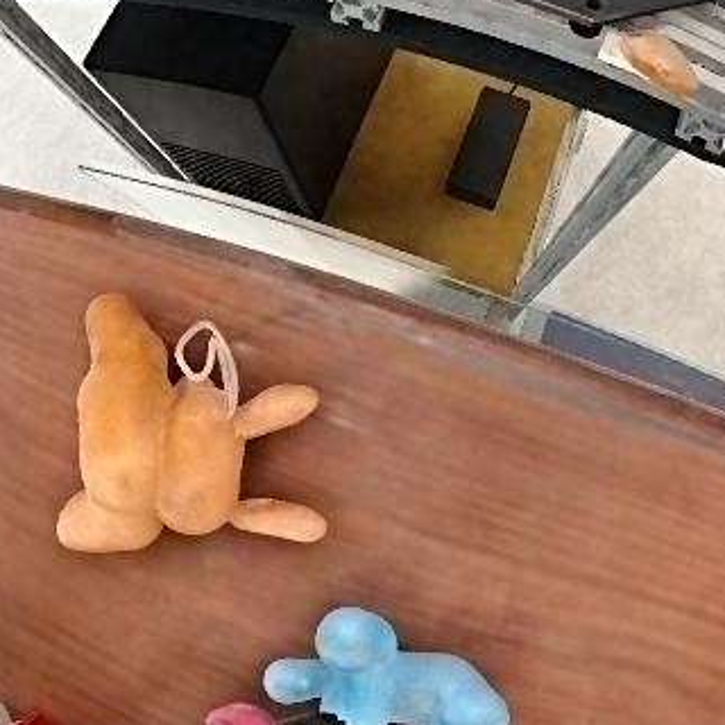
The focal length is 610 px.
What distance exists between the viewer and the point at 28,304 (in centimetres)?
18.8

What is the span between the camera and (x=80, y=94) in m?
0.443

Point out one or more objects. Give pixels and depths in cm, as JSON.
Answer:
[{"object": "orange stuffed toy", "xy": [186, 449], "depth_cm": 15.3}]

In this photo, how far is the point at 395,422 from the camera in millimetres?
173

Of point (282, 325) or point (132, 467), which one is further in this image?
point (282, 325)

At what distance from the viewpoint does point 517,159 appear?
0.679 meters

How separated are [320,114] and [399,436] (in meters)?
0.447

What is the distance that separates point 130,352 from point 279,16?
0.484ft

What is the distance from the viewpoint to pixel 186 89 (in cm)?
41.2

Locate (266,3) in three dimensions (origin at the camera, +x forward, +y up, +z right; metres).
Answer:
(0.212, 0.141, -0.040)

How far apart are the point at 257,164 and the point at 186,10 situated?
0.541 ft

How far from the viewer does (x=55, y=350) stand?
18.5 centimetres

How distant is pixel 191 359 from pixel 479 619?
0.115m

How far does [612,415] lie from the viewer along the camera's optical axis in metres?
0.168

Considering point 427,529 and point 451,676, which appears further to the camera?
point 427,529

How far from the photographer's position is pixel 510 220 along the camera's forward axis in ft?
2.207

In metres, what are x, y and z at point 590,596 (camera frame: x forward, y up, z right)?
(0.163, -0.069, 0.067)

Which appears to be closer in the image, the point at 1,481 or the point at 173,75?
the point at 1,481
